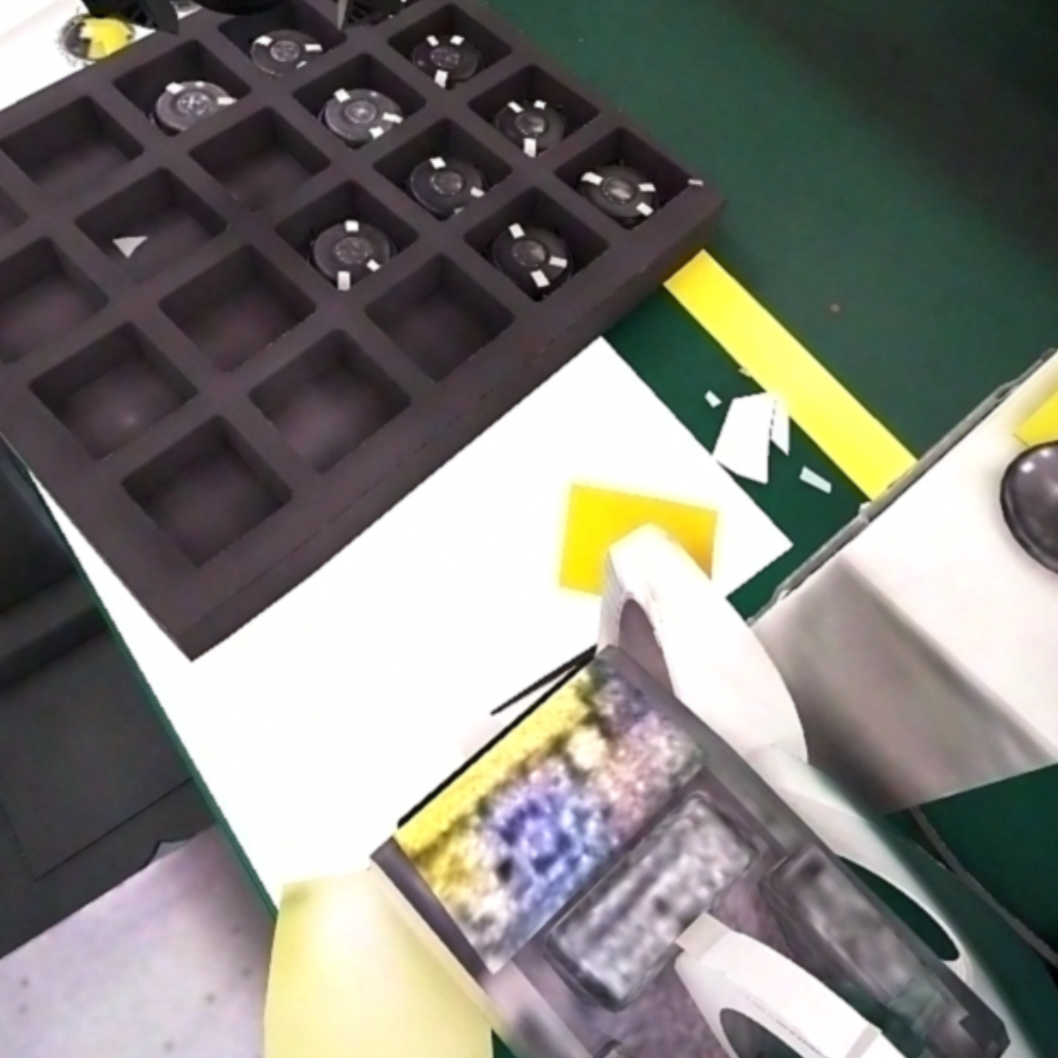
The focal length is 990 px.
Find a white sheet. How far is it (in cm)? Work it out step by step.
Pixel: (427, 606)
Opposite edges: (156, 696), (665, 406)
Size in the image = √((665 − 156)² + (696 − 406)²) = 586 px
Real size ≈ 30.3 cm
Distance from the camera = focal length × real size / size in the image = 990 × 30.3 / 586 = 51.2 cm
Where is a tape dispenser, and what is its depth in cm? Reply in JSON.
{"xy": [613, 918], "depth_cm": 31.0}
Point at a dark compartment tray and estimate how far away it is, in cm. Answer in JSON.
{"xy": [2, 227], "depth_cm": 57.7}
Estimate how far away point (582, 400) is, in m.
0.56
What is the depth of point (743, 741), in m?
0.36
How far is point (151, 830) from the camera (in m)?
1.14
